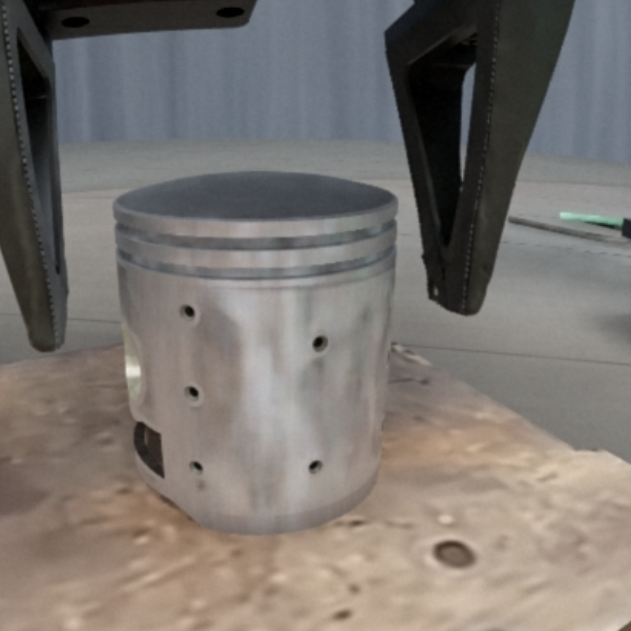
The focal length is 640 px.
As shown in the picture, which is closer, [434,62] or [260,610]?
[260,610]

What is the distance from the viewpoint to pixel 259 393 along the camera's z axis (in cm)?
10.5

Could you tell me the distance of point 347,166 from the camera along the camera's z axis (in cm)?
139.0

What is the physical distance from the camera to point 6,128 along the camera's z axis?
0.092 meters

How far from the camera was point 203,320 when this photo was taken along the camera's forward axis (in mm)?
101

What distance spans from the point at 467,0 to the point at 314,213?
0.186 feet

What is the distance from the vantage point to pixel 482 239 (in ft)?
0.403

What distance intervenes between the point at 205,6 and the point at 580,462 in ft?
0.446

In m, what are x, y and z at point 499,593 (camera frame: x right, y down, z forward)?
(0.033, 0.047, 0.101)

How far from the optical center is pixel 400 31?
14.8 centimetres

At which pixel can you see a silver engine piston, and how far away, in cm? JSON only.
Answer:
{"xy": [225, 274], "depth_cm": 10.0}

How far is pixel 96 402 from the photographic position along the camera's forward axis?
163mm

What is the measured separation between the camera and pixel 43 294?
0.106 metres

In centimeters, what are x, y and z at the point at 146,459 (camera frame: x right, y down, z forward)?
(-3.3, 2.9, 12.3)

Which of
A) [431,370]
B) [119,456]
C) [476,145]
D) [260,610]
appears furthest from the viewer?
[431,370]

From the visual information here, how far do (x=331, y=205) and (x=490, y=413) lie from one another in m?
0.086

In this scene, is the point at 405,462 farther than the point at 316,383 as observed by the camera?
Yes
